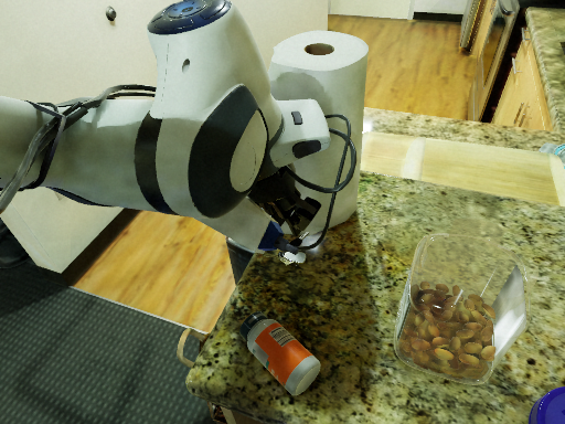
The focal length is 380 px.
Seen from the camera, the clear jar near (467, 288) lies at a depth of 51.4 cm.
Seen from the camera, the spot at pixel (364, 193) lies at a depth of 72.3 cm.
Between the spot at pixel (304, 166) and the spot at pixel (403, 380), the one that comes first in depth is the spot at pixel (403, 380).
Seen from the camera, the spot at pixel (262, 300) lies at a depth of 56.3 cm.
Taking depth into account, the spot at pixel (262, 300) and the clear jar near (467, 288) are 28.4 cm apart.
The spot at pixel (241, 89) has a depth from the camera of 30.7 cm.
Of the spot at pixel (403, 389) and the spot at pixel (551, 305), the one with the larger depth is the spot at pixel (551, 305).
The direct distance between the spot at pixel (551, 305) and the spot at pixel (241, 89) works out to 52.2 cm.
